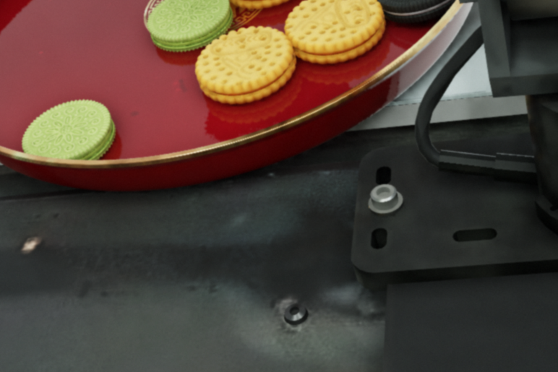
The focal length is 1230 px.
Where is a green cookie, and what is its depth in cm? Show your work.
Position in the image: (203, 19)
Edge pixels: (150, 33), (230, 6)
Size in the image = sqrt((230 - 150)**2 + (33 - 6)**2) = 84 px
Actual size ~ 4.3 cm
Depth = focal length * actual size / size in the image = 1230 * 4.3 / 84 = 63.0 cm
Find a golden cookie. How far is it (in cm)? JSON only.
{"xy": [362, 25], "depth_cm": 58.0}
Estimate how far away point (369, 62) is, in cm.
57.6
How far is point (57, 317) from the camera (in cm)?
50.3
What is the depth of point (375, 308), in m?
0.460
